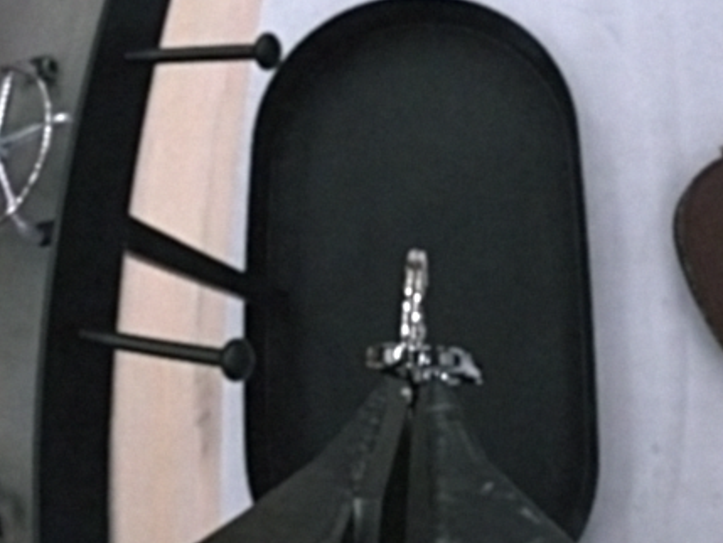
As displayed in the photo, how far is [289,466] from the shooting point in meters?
0.30

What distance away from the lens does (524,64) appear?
0.30 meters

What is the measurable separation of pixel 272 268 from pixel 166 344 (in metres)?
0.19

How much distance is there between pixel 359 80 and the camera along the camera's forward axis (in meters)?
0.32

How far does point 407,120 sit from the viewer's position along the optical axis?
313mm

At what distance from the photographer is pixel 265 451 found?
300mm

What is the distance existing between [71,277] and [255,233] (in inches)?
7.00

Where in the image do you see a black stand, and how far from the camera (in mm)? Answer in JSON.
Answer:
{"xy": [492, 125], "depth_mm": 303}

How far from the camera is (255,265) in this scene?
0.30 metres

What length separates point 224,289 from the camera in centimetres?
23.2

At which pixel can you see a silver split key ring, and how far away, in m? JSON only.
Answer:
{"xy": [418, 301], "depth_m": 0.097}

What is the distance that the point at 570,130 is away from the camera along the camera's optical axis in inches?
11.28

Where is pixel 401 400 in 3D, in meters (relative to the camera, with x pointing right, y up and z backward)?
(0.006, -0.020, -0.096)

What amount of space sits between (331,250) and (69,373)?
0.20 meters

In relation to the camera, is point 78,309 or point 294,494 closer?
point 294,494

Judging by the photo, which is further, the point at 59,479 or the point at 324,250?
the point at 324,250

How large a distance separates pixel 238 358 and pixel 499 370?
0.633ft

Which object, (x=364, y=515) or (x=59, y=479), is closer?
(x=364, y=515)

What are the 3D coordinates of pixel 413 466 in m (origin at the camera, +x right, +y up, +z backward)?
(0.006, -0.023, -0.072)
